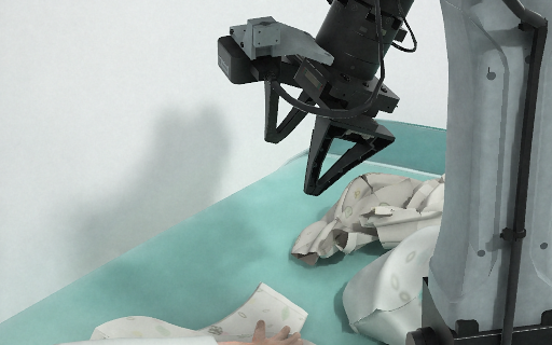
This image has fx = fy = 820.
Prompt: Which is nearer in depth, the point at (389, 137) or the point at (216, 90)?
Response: The point at (389, 137).

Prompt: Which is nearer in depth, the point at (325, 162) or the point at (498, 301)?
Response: The point at (498, 301).

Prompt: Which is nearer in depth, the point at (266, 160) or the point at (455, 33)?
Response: The point at (455, 33).

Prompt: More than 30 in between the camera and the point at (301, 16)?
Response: Yes.

